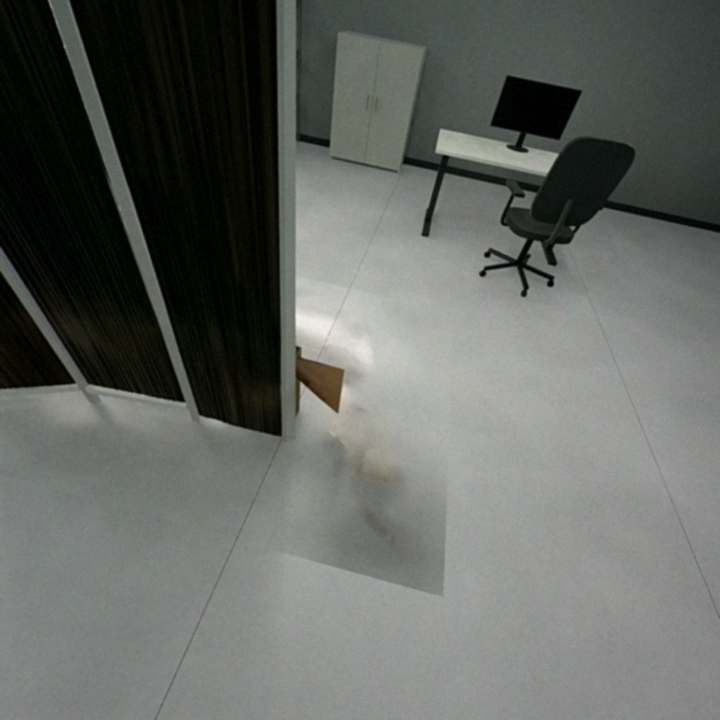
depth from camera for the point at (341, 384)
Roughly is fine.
That's 1.4 metres.
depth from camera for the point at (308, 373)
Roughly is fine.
That's 1.4 metres.
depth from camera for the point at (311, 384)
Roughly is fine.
That's 1.4 metres.
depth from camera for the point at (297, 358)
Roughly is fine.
That's 1.5 metres.
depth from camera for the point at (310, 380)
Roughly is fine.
That's 1.4 metres.
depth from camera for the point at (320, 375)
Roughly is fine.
That's 1.4 metres.
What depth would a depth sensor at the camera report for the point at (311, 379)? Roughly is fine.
I'd say 1.4 metres.
